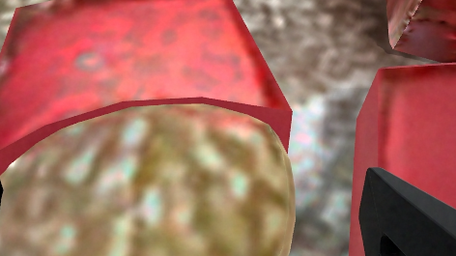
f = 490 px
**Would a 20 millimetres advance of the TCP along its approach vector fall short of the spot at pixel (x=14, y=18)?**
Yes

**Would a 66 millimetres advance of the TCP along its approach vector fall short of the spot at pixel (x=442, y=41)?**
No

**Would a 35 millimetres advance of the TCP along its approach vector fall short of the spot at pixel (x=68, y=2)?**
Yes

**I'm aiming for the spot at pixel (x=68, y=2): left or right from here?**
Left

